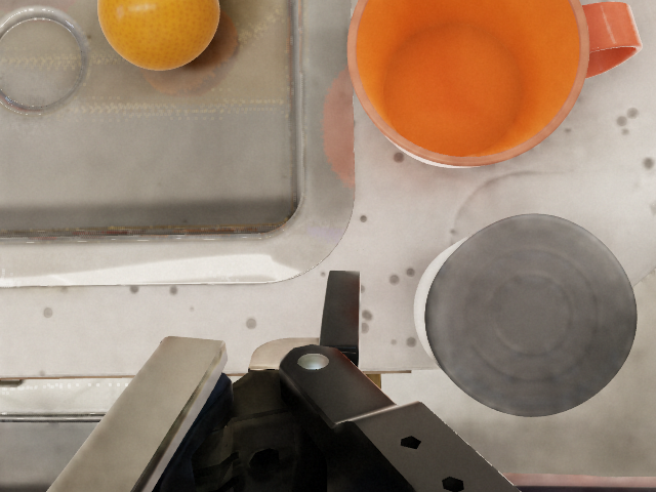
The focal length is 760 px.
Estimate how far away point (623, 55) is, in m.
0.205
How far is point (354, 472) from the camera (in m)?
0.097
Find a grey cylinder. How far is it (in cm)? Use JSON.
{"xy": [476, 312], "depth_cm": 16.1}
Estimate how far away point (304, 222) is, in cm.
22.5
